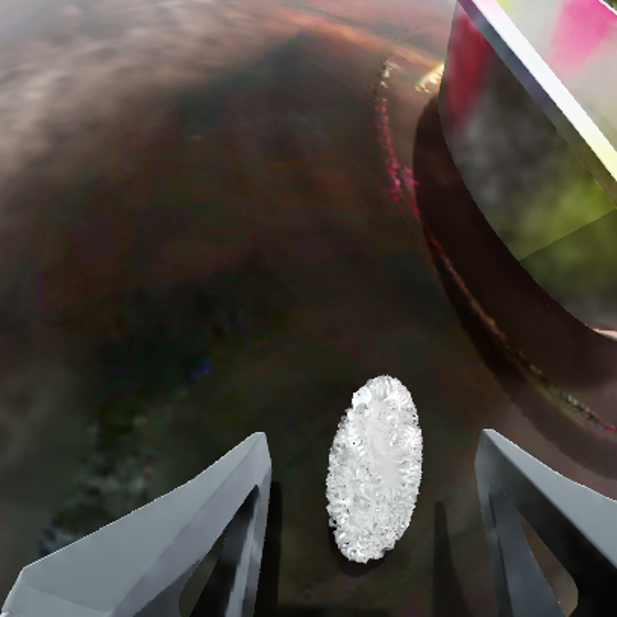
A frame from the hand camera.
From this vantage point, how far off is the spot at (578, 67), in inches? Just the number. 10.1
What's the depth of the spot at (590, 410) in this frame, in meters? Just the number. 0.182
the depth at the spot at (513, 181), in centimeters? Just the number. 14.9
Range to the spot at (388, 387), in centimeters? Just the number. 12.4
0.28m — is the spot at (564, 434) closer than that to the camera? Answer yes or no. yes
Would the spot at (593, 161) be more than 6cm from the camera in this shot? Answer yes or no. yes
